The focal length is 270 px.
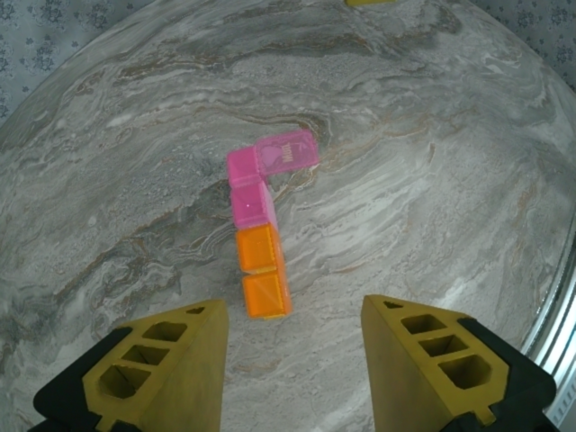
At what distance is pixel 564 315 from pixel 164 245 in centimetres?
42.2

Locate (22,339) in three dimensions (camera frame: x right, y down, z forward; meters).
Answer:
(-0.284, 0.132, 0.167)

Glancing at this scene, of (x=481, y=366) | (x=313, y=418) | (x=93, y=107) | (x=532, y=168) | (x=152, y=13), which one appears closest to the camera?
(x=481, y=366)

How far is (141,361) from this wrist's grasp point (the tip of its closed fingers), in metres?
0.055

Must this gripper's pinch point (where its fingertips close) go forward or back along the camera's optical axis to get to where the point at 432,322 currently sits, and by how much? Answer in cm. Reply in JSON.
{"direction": "back", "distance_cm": 2.7}

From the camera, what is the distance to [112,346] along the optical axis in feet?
0.172

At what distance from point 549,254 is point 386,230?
0.669ft

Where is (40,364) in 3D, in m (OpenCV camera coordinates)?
(-0.248, 0.149, 0.161)

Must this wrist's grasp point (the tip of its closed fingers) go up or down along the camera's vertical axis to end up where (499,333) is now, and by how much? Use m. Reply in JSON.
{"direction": "down", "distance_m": 0.070}

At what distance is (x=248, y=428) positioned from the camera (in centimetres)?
15.6

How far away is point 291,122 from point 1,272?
381mm

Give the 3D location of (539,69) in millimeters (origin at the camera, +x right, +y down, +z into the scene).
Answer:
(461, -268, 289)

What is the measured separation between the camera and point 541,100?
10.29 inches

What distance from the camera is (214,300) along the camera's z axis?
86 mm

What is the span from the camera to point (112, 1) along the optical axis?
28.1cm

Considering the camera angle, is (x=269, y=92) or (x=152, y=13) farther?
(x=152, y=13)

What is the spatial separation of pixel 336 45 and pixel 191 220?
0.252 meters

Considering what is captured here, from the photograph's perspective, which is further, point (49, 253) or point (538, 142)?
point (538, 142)

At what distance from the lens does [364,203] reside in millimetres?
210

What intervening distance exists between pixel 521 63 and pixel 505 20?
0.212m

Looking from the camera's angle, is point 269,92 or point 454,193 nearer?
point 454,193

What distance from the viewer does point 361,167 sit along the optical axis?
0.720 feet

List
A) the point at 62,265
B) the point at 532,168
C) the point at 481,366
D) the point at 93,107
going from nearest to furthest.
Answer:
the point at 481,366
the point at 62,265
the point at 532,168
the point at 93,107

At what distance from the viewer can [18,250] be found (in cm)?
19.7

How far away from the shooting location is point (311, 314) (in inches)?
7.25

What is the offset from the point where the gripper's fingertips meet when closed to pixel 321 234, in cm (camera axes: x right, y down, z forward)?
(2.3, -2.0, 10.8)

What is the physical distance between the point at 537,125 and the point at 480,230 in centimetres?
22.2
